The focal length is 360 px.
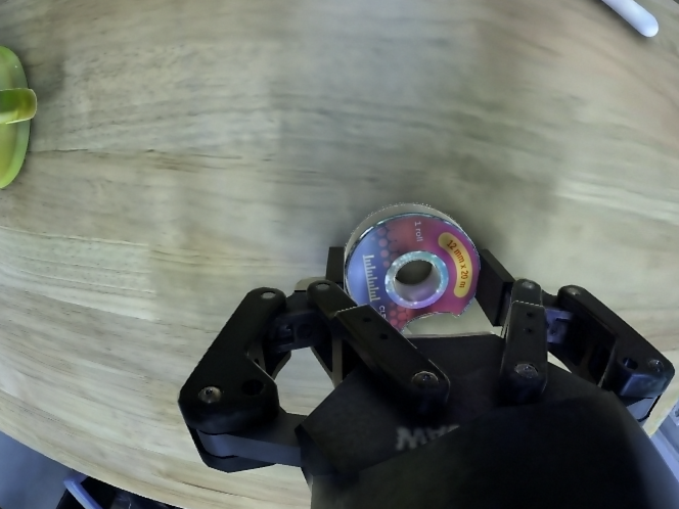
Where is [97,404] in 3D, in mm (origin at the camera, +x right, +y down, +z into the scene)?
(-203, 126, 232)

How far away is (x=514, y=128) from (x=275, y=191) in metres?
0.12

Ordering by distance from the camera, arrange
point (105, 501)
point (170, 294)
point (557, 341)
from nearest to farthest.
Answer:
point (557, 341) < point (170, 294) < point (105, 501)

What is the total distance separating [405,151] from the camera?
0.494ft

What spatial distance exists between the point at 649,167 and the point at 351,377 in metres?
0.20

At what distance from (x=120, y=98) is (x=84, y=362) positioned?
0.635ft

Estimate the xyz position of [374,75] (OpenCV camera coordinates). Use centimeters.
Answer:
(1.5, -7.6, 13.8)

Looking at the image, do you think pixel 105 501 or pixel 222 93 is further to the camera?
pixel 105 501

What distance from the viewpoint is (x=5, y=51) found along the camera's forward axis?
11.9 centimetres

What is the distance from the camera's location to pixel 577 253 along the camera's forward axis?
0.17 meters

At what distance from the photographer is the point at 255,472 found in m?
0.25

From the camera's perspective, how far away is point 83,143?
150 millimetres

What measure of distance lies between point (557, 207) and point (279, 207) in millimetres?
140

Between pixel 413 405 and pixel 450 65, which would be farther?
pixel 450 65

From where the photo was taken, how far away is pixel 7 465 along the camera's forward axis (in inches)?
34.89

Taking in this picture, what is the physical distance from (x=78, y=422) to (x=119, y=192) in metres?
0.25

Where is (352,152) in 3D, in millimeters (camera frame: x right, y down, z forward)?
(6, -45, 152)

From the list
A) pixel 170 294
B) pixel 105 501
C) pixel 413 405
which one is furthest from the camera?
pixel 105 501

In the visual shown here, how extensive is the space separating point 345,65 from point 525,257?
129mm

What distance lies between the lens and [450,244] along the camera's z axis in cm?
15.1

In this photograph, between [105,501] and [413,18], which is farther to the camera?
[105,501]

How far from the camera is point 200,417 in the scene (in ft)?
0.23

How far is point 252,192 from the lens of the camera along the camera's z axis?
0.16 meters
